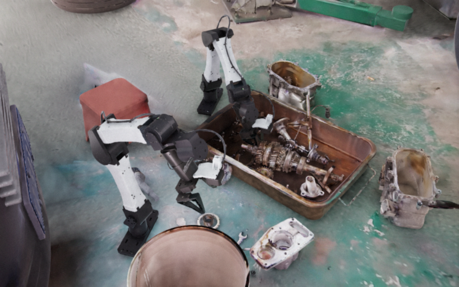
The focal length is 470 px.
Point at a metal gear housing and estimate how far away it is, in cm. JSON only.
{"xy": [271, 249], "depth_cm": 144.4}
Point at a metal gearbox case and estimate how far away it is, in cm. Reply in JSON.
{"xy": [405, 180], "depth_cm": 176.7}
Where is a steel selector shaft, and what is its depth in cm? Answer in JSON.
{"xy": [318, 158], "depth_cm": 186.1}
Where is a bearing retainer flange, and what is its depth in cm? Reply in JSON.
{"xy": [309, 191], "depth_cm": 174.1}
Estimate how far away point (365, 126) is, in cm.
206.5
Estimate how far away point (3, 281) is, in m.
1.04
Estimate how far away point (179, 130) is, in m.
1.25
